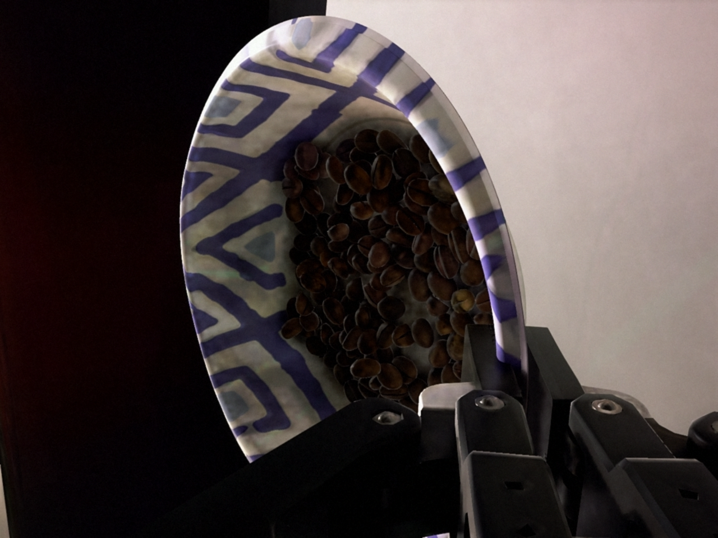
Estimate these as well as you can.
- the coffee bean located at <389, 140> distance to camera (inches): 8
- point <193, 21> depth estimate (inches): 32
- camera range to point <640, 325> (inches): 8
- Euclidean the coffee bean located at <389, 140>–point <265, 274> (inches): 3
